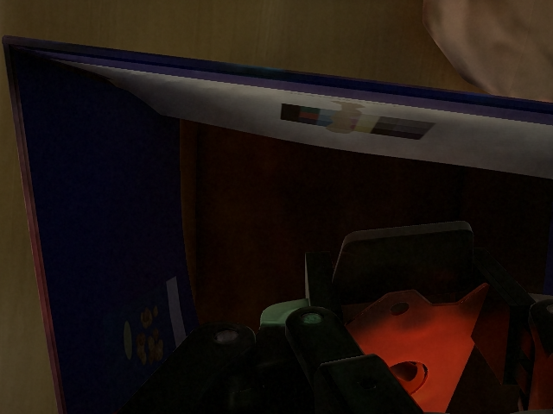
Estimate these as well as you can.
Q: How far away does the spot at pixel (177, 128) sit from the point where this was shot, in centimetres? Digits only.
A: 19.7
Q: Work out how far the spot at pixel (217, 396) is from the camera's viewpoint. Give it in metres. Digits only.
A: 0.117
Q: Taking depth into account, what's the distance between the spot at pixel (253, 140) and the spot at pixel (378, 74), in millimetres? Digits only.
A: 84
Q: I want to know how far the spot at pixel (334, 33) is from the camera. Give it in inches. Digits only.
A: 13.2
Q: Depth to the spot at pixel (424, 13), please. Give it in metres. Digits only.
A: 0.303
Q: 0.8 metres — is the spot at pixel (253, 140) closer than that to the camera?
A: Yes.
